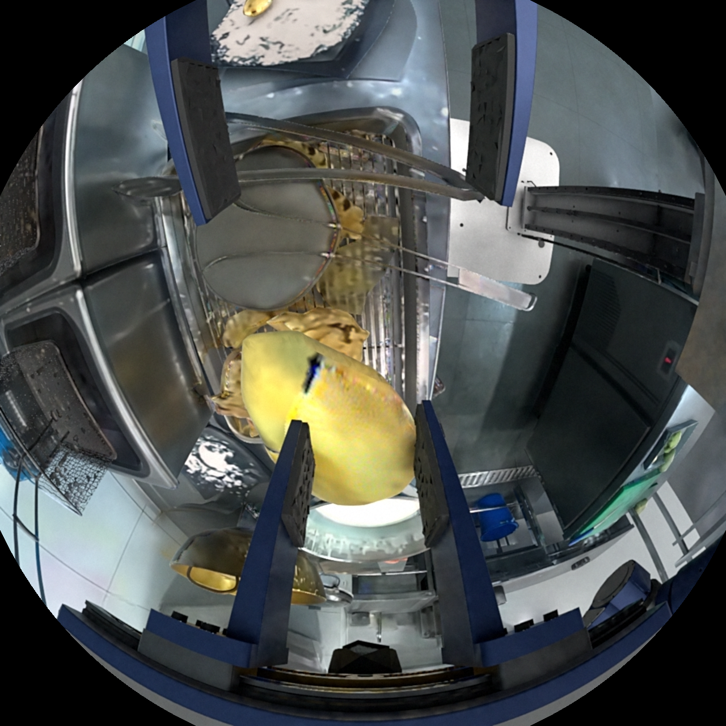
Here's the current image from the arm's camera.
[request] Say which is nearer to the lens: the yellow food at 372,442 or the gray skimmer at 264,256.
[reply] The yellow food.
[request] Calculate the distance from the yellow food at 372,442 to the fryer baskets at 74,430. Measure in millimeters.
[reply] 452mm.
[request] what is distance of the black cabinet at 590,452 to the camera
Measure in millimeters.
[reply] 871mm.
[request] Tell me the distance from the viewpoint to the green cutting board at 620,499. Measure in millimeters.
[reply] 677mm.
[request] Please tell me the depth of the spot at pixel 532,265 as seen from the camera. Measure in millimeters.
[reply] 780mm.
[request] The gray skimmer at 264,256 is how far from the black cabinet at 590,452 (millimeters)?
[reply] 1353mm.
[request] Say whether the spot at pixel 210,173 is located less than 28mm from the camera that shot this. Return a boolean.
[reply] False
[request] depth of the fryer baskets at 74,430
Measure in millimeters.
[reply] 233mm.
